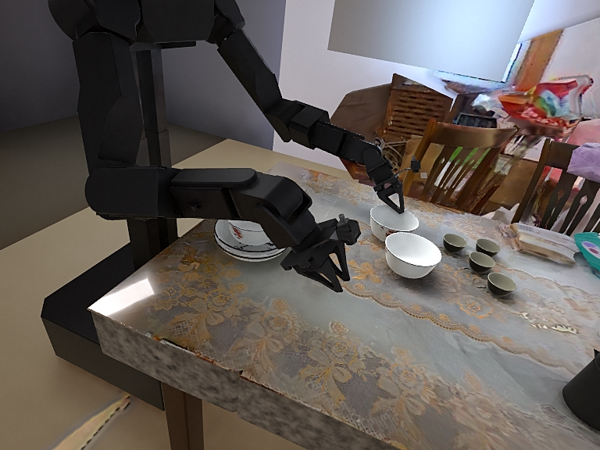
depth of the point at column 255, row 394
Its depth is about 22.7 in.
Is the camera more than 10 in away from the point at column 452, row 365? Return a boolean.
True
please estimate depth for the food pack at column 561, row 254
37.2 in, roughly.
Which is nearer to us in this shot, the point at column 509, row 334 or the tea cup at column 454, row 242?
The point at column 509, row 334 is closer to the camera.
